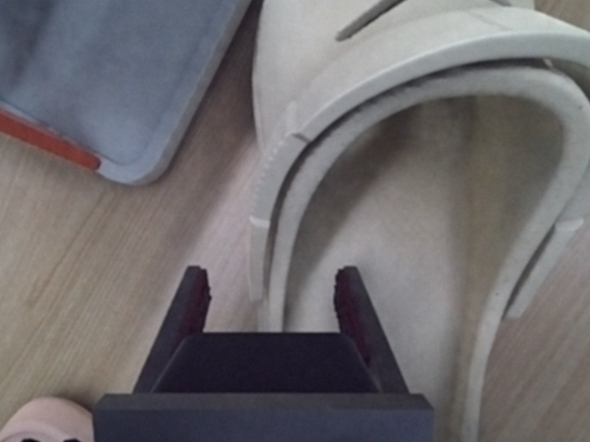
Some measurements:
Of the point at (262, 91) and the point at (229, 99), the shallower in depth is the point at (262, 91).
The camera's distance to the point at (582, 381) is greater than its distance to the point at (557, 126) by 82 millimetres.
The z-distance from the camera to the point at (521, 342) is 158 millimetres.
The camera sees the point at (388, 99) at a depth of 70 millimetres.
